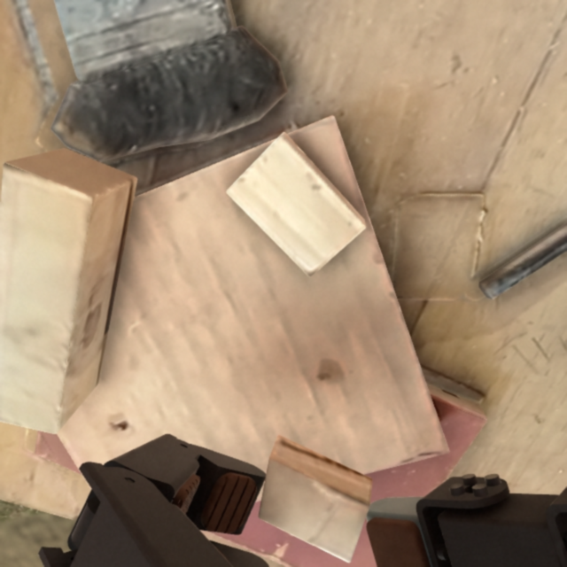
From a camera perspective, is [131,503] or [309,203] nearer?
[131,503]

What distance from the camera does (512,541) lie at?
0.399ft

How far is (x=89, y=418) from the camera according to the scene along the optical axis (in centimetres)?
20.5

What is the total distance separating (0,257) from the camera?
0.490 feet

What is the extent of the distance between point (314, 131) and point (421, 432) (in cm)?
11.7

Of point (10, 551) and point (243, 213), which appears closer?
point (243, 213)

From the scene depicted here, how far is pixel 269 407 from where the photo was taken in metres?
0.194

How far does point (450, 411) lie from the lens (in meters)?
0.210

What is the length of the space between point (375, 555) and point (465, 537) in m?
0.033

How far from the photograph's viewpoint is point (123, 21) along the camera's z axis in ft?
0.552

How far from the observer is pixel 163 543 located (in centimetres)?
8.6

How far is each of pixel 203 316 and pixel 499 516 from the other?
0.111 meters

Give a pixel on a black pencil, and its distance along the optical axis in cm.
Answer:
[520,267], 19.2 cm

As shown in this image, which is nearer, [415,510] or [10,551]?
[415,510]

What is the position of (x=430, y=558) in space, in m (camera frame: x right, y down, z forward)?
(0.041, 0.077, 0.141)

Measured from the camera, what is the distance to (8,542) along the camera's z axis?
1.358m

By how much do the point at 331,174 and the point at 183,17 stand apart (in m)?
0.071

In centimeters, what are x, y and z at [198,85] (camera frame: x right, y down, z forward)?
(-2.9, -6.7, 17.2)
